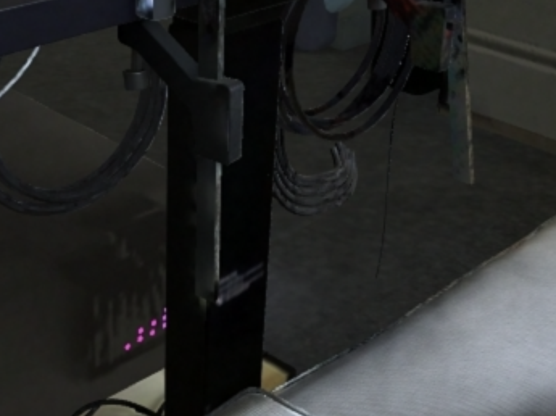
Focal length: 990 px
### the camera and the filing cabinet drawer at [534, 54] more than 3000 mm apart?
No.

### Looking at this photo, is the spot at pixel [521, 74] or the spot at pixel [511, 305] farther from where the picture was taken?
The spot at pixel [521, 74].

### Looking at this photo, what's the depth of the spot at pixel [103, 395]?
1169 mm.

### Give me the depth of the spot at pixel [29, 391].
1076 mm.

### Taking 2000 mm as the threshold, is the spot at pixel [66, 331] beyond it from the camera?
No.

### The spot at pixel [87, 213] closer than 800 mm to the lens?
No.

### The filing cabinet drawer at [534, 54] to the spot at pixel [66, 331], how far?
1400 mm.

